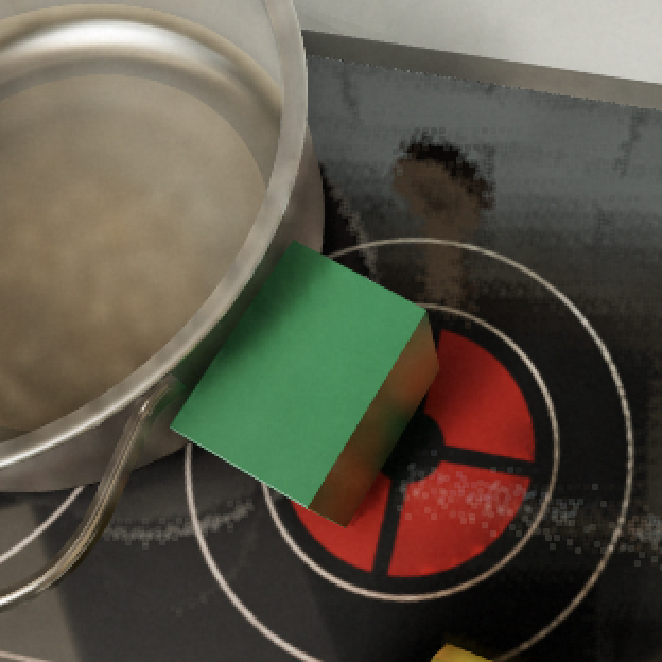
closer: pixel (635, 32) or the green block at (310, 355)	The green block at (310, 355).
distance from camera to pixel (382, 192)	19.3 centimeters.
pixel (370, 208) observed depth	19.2 centimeters.
